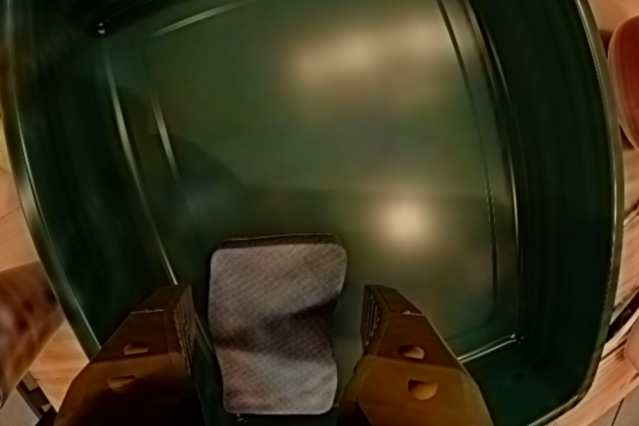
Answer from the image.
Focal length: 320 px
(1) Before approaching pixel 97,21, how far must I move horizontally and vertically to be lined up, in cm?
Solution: 11.3 to the left and 16.1 up
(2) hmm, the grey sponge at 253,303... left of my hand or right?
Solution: left
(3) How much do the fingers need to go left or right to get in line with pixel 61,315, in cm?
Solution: 14.6 to the left
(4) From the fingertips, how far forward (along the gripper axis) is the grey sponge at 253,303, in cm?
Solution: 1.4
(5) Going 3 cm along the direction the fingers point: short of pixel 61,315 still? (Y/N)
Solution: N
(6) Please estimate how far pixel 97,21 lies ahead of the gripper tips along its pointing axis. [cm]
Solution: 3.6
